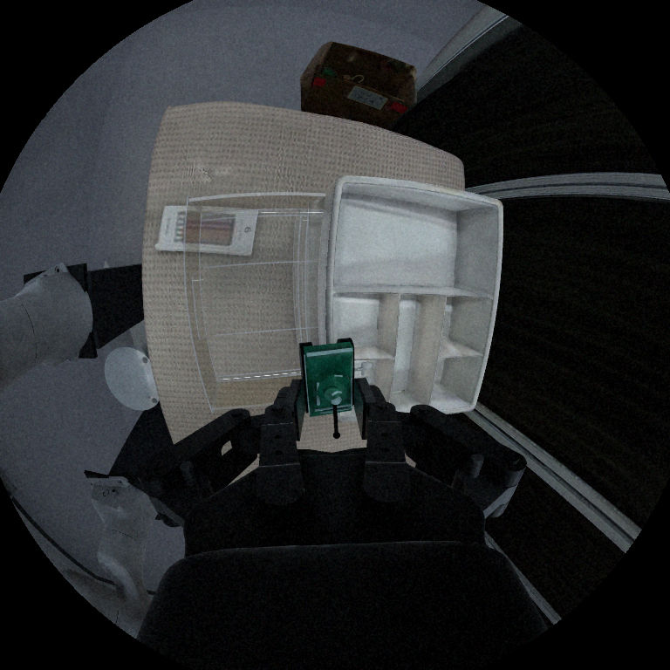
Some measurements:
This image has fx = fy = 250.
pixel (153, 269) z-depth (m)	0.311
depth offset pixel (332, 140) relative to pixel (468, 205) (m)	0.136
estimated depth of pixel (562, 357) (m)	0.288
true distance pixel (332, 140) to the green toy tank at pixel (334, 381) (m)	0.393
